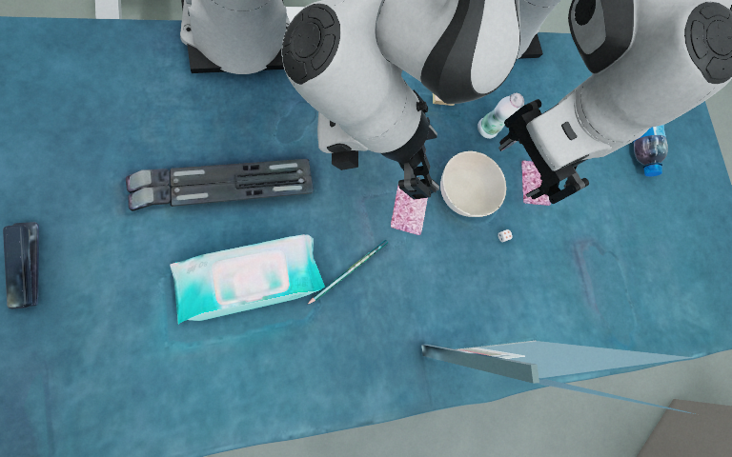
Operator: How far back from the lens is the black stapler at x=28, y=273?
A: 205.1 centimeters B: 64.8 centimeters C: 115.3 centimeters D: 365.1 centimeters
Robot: B
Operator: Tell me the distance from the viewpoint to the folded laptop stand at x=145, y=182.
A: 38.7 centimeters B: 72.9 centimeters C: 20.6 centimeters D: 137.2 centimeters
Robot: B
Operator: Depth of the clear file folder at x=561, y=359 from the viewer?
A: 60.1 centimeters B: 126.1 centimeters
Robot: A
